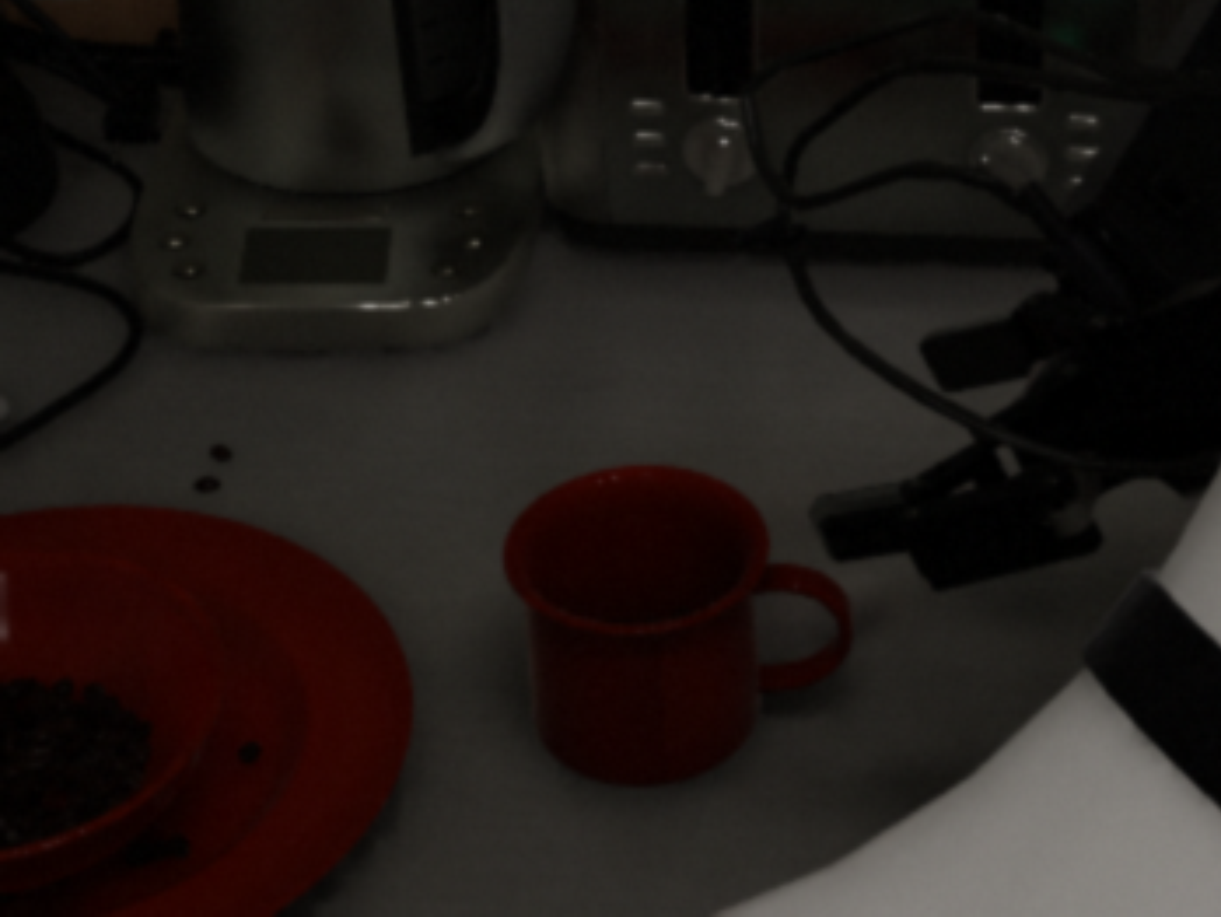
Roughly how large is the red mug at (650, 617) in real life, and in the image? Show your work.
Actual span ≈ 11.0 cm
Opposite edges: (545, 490), (748, 734)
Span in pixels = √((748 − 545)² + (734 − 490)²) = 317 px
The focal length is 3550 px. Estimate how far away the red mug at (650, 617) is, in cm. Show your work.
Depth = focal length × actual span / span in pixels = 3550 × 11.0 / 317 = 123.2 cm
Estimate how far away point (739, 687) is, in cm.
122.2
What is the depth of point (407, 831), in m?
1.21
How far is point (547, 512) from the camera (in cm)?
123.2
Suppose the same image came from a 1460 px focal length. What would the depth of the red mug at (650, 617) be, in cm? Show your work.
Depth = focal length × actual span / span in pixels = 1460 × 11.0 / 317 = 50.7 cm
